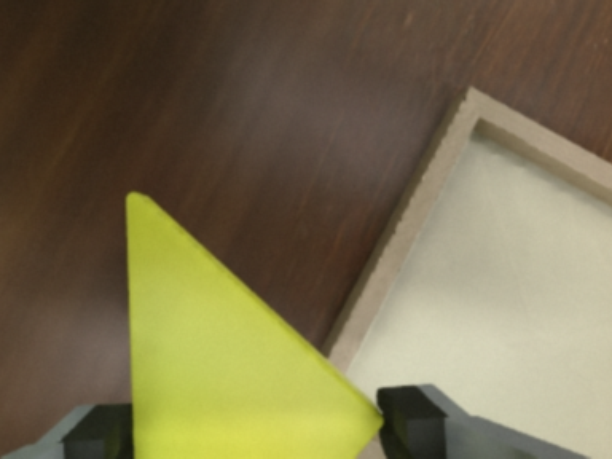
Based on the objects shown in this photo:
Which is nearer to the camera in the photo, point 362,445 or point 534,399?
point 362,445

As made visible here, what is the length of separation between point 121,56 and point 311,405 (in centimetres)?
15.7

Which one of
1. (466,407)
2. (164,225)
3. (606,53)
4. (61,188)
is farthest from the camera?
(606,53)

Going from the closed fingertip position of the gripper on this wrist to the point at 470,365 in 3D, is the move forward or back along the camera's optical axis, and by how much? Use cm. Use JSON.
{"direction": "forward", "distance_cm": 5.6}

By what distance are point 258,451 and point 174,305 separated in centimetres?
4.4

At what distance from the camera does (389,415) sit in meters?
0.08

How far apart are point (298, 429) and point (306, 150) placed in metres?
0.10

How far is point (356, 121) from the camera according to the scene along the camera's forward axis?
0.451ft

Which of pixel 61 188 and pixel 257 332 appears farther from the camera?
pixel 61 188

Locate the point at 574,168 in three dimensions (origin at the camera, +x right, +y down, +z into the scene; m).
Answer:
(0.111, -0.026, 0.138)

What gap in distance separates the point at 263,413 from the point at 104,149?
12.3 centimetres

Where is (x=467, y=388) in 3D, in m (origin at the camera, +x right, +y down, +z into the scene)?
(0.068, 0.068, 0.135)

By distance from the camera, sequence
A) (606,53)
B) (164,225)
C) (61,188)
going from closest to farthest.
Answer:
(164,225) < (61,188) < (606,53)

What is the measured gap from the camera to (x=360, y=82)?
13.9 centimetres

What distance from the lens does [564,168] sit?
0.14m

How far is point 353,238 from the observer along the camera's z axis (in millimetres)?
134

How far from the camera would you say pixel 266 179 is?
129 millimetres

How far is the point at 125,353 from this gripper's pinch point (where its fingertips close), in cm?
7.4

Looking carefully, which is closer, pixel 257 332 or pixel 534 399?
pixel 257 332

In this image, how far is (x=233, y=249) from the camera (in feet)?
0.41

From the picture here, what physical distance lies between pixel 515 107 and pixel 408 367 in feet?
0.42

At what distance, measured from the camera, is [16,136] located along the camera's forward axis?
4.44 inches

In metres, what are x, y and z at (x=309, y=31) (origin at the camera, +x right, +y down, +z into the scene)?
(0.001, -0.092, 0.136)

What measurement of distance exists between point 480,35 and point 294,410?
0.583 feet

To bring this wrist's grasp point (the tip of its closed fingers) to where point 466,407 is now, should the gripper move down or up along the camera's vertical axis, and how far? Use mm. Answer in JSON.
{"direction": "down", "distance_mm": 23}

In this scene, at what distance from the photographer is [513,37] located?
152mm

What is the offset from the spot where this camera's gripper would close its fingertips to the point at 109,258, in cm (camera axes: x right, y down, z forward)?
(-7.3, -4.0, 3.6)
